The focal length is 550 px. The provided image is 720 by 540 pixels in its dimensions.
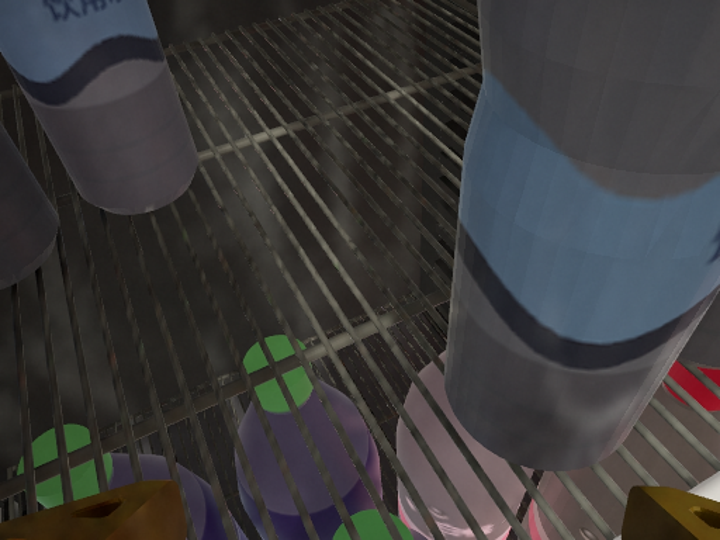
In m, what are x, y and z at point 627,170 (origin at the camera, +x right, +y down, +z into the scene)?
(0.039, -0.014, 0.080)

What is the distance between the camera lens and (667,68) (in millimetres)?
66

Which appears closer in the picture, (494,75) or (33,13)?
(494,75)

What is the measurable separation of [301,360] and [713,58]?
0.149m

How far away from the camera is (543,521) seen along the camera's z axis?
37.8 cm

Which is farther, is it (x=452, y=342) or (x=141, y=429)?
(x=141, y=429)

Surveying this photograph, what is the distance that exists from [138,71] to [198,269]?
0.257 feet

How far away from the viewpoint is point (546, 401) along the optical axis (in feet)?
0.406

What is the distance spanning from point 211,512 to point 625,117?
0.307m

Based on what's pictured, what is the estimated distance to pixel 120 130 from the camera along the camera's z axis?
0.697 feet

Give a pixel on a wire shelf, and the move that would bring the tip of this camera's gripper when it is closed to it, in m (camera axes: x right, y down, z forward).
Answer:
[276, 370], offset (-0.034, -0.005, 0.095)

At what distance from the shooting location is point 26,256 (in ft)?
0.704

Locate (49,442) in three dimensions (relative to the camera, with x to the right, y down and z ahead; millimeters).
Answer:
(-135, 75, 238)

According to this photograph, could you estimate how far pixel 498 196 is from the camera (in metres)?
0.097

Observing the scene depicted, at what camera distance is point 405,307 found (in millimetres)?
204

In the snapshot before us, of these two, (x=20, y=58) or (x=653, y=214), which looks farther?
(x=20, y=58)

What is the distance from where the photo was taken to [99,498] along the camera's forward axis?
8.3cm

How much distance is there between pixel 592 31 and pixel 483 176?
0.115 ft
